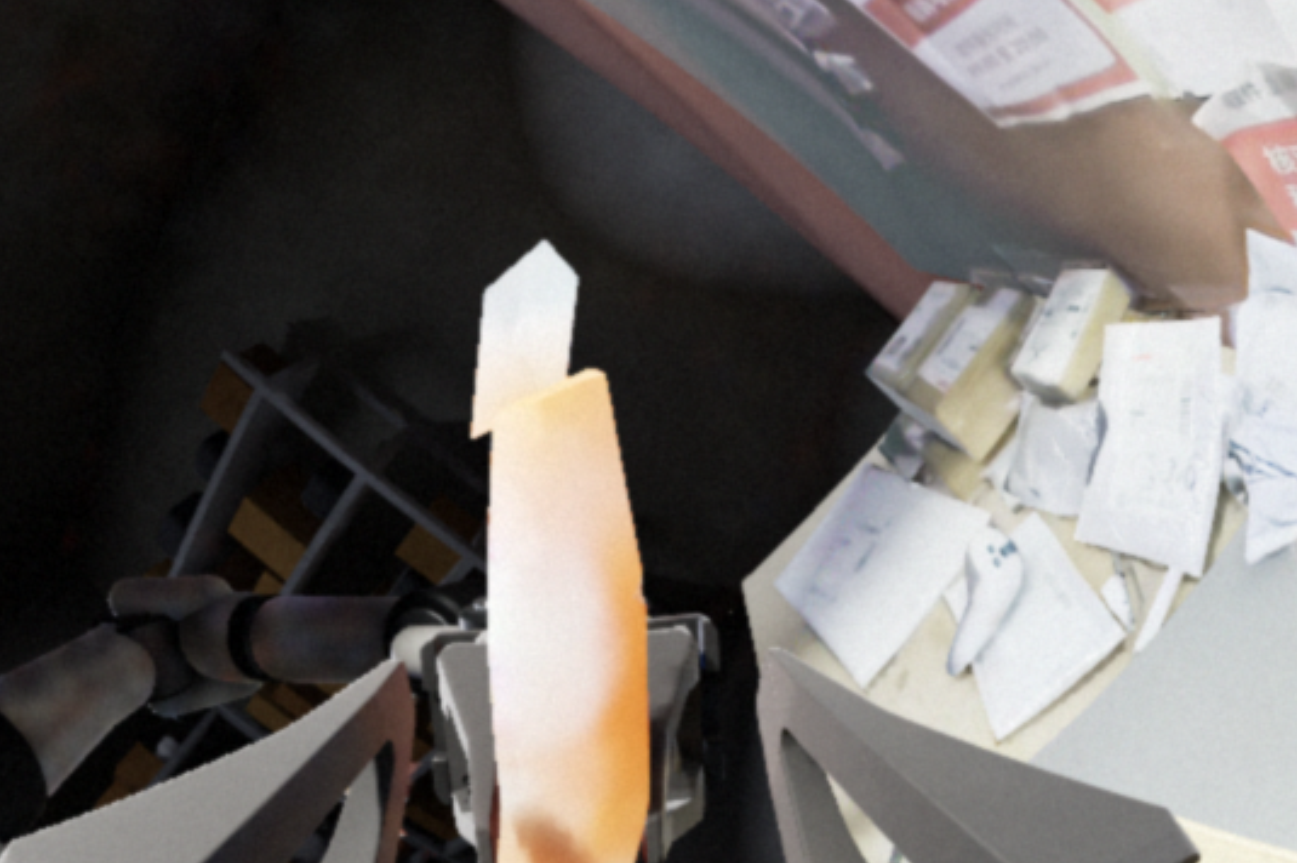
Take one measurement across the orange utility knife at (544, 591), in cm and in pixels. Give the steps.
True size ≈ 3.0 cm
Opposite edges: (487, 594), (639, 587)
Apparent size = √((639 - 487)² + (594 - 587)²) = 152 px
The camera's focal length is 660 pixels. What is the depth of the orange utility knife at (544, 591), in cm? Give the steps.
Depth = focal length · true size / apparent size = 660 · 3.0 / 152 = 13.0 cm
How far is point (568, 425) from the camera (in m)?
0.13
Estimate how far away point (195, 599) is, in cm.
41.6
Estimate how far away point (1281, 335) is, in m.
0.24
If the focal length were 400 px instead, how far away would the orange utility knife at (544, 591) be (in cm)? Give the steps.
Depth = focal length · true size / apparent size = 400 · 3.0 / 152 = 7.9 cm
